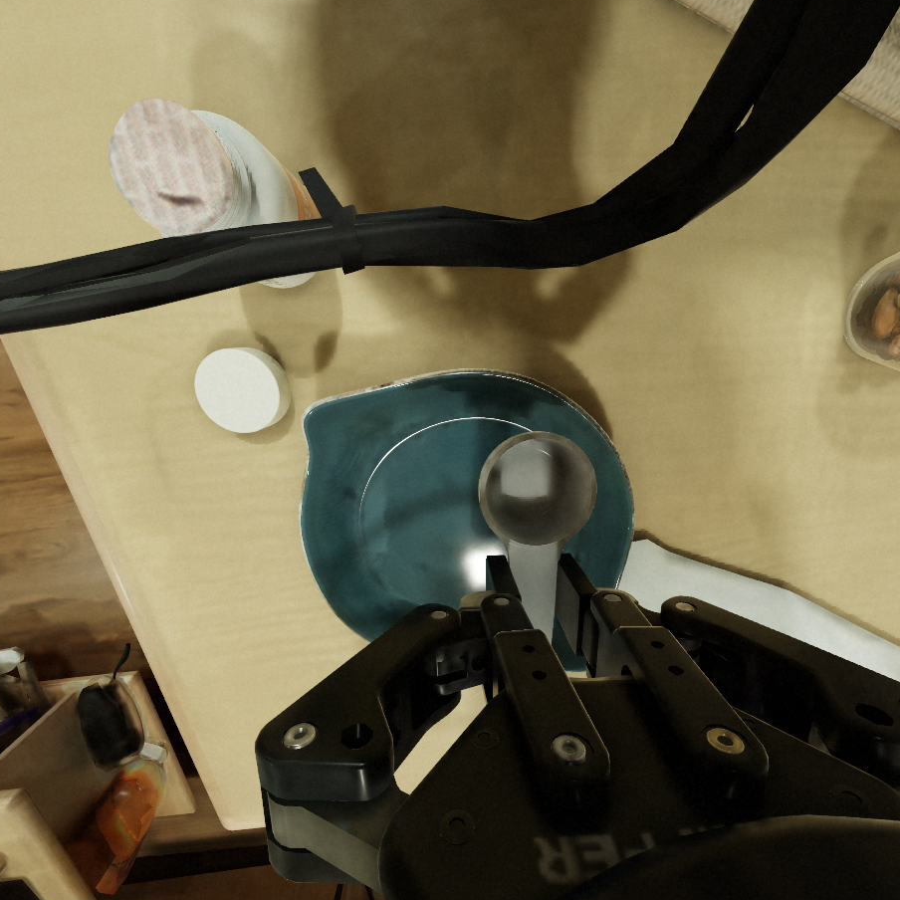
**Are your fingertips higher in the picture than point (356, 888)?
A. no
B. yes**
B. yes

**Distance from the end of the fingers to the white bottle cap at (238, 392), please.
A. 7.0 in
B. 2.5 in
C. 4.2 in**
A. 7.0 in

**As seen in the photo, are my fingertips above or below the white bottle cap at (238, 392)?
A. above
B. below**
B. below

